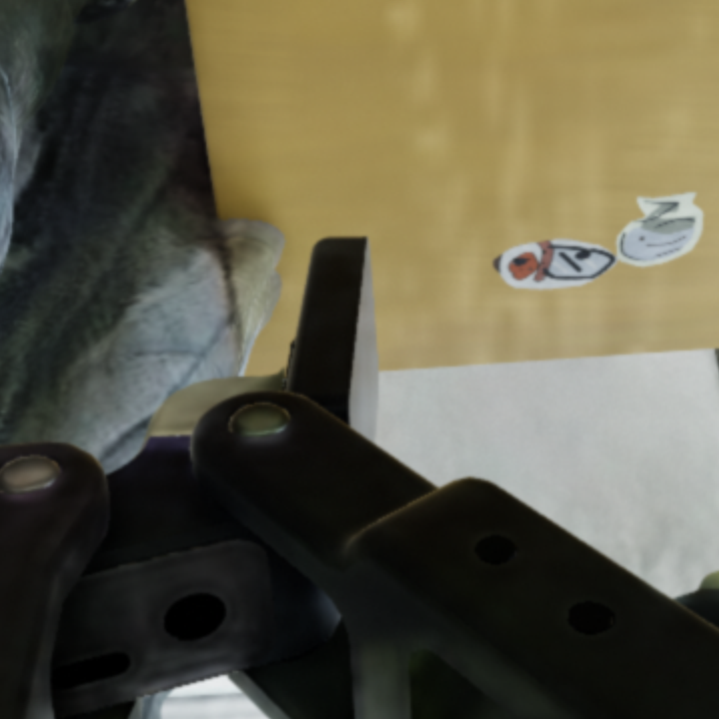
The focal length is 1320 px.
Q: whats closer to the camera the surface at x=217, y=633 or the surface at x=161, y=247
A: The surface at x=217, y=633.
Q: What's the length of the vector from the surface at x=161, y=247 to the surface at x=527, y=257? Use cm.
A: Around 17.1 centimeters.
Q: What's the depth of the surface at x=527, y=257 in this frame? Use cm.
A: Around 61.8 centimeters.
